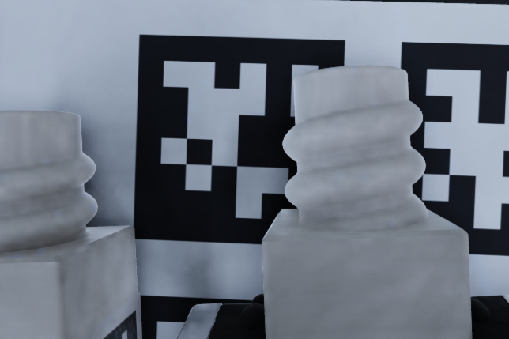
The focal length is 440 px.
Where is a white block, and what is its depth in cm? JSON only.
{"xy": [370, 299], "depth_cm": 6.3}
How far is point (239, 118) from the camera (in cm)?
10.1
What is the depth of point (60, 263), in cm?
7.2
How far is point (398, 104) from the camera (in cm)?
6.9
